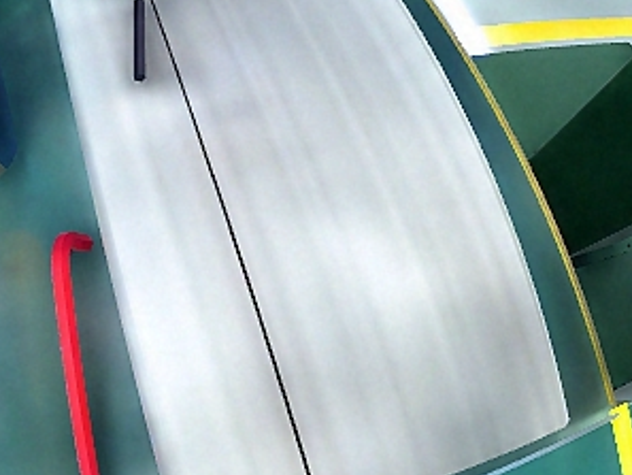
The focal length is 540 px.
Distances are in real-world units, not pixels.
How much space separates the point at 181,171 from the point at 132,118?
2.7 cm

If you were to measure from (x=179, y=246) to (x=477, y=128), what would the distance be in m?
0.13

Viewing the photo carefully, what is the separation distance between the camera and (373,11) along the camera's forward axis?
7.75 inches

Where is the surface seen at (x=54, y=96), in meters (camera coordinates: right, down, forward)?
(-0.104, -0.063, 0.200)

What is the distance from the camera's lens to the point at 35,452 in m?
0.16

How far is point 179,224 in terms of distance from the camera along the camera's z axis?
162 millimetres

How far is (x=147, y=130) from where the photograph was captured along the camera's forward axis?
171 millimetres

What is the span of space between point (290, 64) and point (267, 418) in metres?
0.12

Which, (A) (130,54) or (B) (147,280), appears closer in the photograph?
(B) (147,280)

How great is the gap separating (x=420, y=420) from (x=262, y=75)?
125 millimetres

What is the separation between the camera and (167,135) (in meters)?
0.17

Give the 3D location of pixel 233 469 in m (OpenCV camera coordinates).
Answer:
(-0.022, 0.065, 0.140)

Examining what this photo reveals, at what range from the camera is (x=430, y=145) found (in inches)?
7.14

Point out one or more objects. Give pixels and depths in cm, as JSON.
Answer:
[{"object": "red hex key", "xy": [58, 271], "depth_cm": 15.1}]

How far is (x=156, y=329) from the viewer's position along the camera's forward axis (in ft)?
0.49

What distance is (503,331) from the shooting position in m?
0.17
